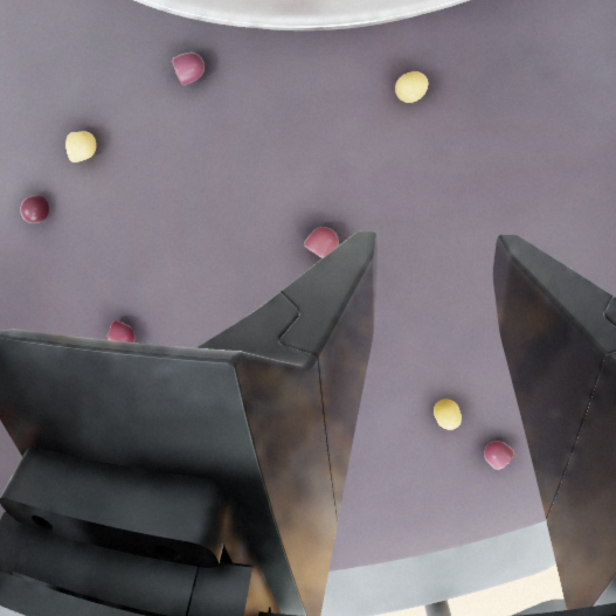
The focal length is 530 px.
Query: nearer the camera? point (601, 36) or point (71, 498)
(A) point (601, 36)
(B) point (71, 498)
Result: B
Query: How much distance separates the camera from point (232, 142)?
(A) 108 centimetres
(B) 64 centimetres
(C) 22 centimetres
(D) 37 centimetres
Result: C
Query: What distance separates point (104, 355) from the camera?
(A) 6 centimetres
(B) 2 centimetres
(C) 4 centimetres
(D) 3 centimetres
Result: C
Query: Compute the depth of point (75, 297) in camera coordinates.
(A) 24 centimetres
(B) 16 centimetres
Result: A
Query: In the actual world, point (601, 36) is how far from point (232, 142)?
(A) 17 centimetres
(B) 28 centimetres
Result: A
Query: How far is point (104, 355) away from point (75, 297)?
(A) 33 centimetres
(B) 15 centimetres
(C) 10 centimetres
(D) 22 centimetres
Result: D
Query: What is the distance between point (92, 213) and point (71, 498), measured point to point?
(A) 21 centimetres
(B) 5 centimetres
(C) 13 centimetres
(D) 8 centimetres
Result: A
